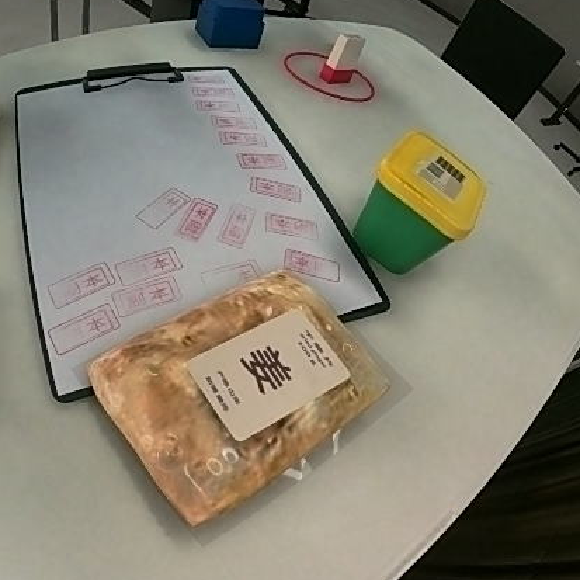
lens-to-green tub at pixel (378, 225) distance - 0.280 meters
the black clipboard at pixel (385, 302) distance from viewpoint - 0.285 meters
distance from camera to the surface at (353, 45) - 0.418 meters
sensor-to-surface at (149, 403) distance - 0.174 meters
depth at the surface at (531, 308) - 0.354 meters
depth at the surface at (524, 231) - 0.426 meters
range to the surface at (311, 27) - 0.563 meters
